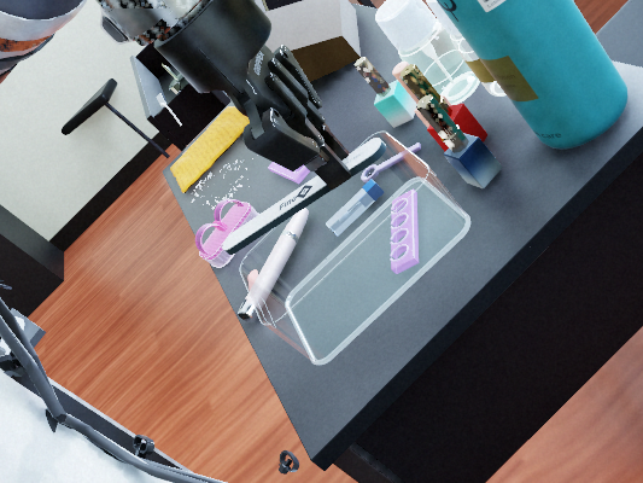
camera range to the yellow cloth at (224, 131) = 118 cm
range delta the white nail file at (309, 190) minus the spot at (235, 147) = -48 cm
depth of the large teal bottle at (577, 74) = 56 cm
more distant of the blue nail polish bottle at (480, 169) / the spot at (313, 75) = The spot at (313, 75)
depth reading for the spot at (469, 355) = 61 cm
